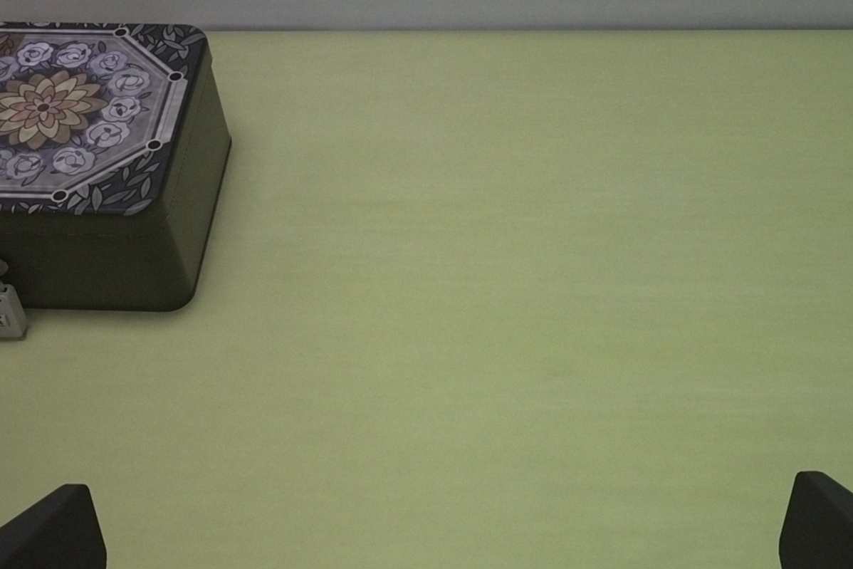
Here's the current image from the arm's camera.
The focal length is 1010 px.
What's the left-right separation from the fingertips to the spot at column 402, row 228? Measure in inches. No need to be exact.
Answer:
left by 1 in
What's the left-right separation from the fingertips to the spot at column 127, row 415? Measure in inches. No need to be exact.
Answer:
left by 6 in
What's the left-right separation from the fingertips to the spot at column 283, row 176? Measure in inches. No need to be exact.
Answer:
left by 3 in
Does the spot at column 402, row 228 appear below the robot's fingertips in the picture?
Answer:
no
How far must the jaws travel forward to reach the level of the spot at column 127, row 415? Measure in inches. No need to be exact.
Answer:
10 in
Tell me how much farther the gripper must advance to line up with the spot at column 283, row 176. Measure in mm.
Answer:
386 mm
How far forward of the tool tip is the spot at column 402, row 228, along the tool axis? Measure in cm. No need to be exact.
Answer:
35 cm
